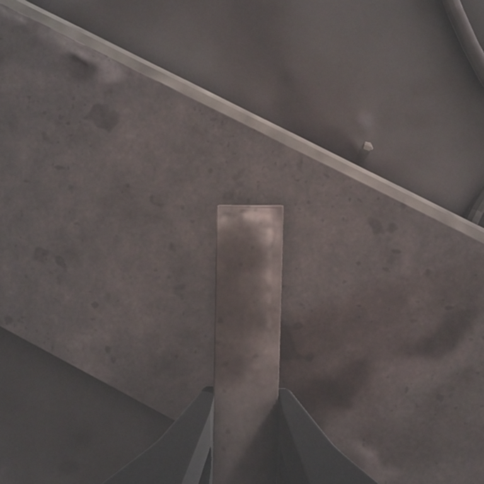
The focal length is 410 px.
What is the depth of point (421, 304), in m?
0.135
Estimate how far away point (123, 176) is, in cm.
13.5
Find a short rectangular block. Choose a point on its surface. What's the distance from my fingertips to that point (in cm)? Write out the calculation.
Where the fingertips would meet: pixel (246, 406), depth ≈ 11.1 cm
Short rectangular block: pixel (236, 412), depth ≈ 10.1 cm
Forward = object depth − fingertip depth = 10.1 − 11.1 = -1.0 cm
Right of the fingertips ≈ -0.3 cm
Down from the fingertips ≈ -0.2 cm
Distance = √(forward² + right² + down²) = √((-1.0)² + (-0.3)² + (-0.2)²) = 1.1 cm
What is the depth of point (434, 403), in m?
0.138
